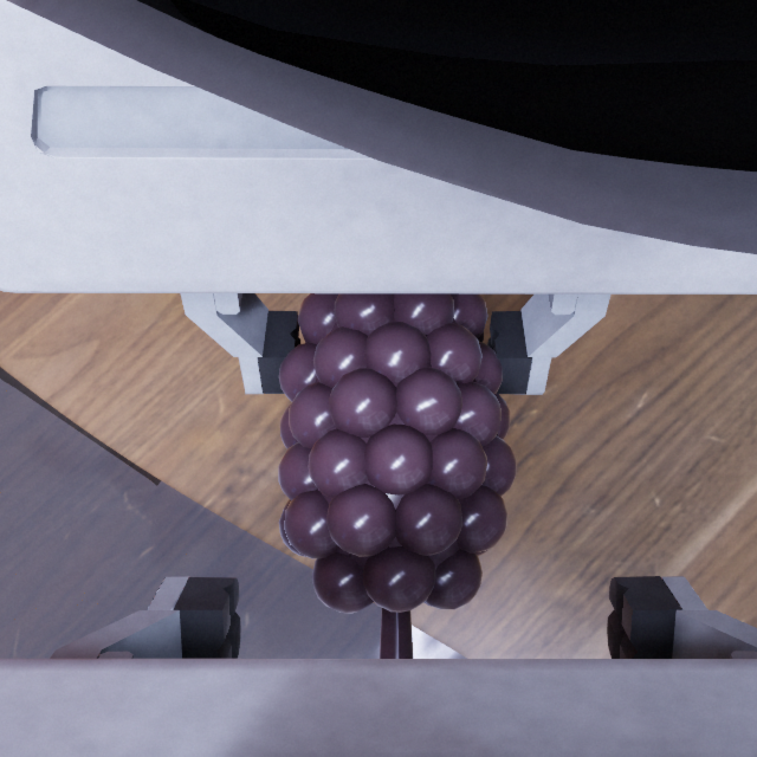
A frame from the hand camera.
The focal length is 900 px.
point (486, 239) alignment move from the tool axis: 1 centimeter right, 7 centimeters up.
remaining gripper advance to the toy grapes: 3 centimeters.
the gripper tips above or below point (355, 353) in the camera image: Below.
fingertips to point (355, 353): 6 centimeters.
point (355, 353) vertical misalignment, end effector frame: Move the gripper 5 centimeters up.
